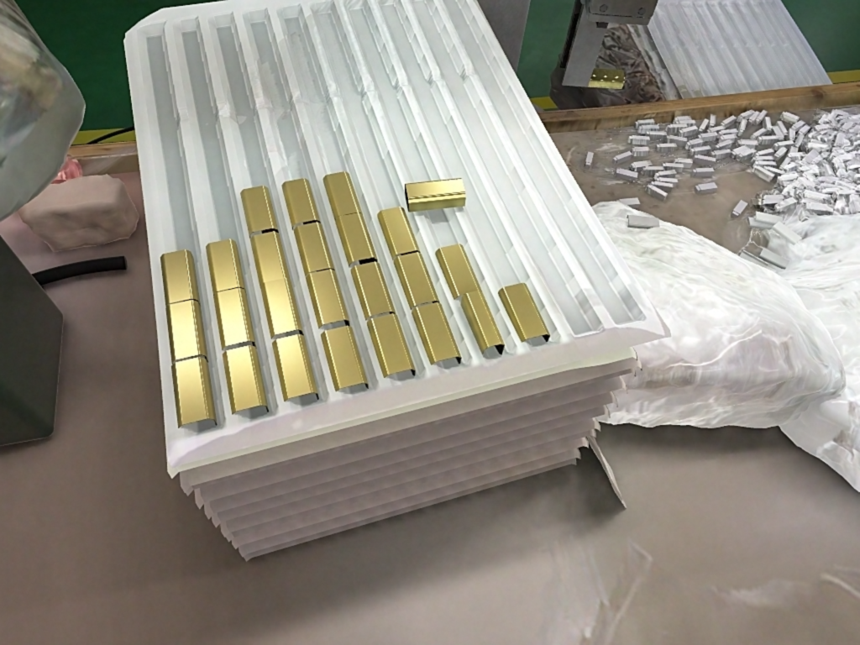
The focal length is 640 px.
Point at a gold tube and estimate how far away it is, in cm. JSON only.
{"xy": [186, 322], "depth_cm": 37.6}
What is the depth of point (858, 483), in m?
0.596
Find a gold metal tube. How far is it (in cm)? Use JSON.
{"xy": [598, 78], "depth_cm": 57.2}
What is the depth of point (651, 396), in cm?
56.2
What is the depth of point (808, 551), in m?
0.572
